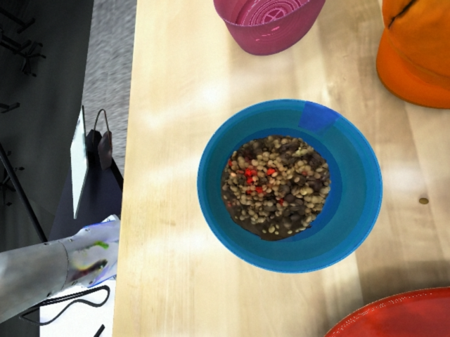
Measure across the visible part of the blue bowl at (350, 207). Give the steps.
True span ≈ 12.0 cm
Opposite edges: (289, 99), (289, 273)
Span in pixels = 273 - 99 = 174 px
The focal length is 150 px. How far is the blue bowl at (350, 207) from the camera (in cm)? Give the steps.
Distance = focal length * true span / span in pixels = 150 * 12.0 / 174 = 10.3 cm
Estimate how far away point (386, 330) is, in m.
0.098
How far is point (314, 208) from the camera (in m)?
0.122
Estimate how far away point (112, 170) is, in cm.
55.7
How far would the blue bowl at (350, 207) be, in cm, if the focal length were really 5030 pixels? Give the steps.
Distance = focal length * true span / span in pixels = 5030 * 12.0 / 174 = 346.9 cm
